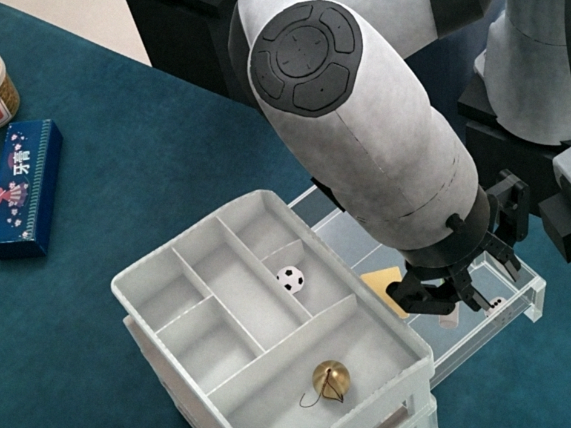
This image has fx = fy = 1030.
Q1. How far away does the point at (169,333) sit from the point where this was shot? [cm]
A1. about 78.9 centimetres

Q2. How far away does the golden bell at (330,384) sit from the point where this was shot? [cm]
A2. about 76.2 centimetres

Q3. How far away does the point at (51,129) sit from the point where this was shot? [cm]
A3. about 117.3 centimetres

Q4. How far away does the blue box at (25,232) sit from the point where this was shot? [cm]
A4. about 110.2 centimetres

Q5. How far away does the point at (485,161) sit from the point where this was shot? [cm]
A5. about 117.1 centimetres

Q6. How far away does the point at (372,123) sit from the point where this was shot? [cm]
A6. about 57.5 centimetres

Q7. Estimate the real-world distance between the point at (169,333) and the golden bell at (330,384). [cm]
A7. about 13.0 centimetres

